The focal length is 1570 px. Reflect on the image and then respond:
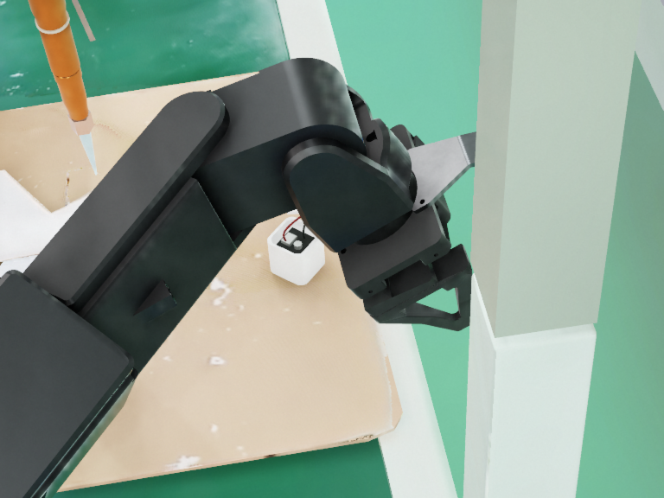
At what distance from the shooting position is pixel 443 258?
3.048 ft

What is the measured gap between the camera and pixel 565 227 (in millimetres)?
541

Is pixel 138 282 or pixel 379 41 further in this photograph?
pixel 379 41

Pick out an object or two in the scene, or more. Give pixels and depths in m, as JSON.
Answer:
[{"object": "white plug housing", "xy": [296, 252], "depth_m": 1.100}]

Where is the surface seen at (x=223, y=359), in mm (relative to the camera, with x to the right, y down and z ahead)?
(-74, 75, 1070)

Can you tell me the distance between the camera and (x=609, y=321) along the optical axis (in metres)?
1.097

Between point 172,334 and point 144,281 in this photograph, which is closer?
point 144,281

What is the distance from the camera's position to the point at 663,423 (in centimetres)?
103.5

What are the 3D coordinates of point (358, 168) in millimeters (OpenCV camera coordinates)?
(15, -45, 862)

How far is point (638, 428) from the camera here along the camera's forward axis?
1.033 metres

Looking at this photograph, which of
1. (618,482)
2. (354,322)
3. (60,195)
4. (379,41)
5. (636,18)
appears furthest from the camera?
(379,41)

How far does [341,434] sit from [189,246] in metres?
0.226

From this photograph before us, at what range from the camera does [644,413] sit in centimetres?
104.1

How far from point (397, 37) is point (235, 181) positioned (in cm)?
49.0

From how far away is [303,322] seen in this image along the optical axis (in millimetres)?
1090

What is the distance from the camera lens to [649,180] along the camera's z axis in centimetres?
119.3

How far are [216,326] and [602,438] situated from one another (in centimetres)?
27.5

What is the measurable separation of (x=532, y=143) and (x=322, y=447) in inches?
21.20
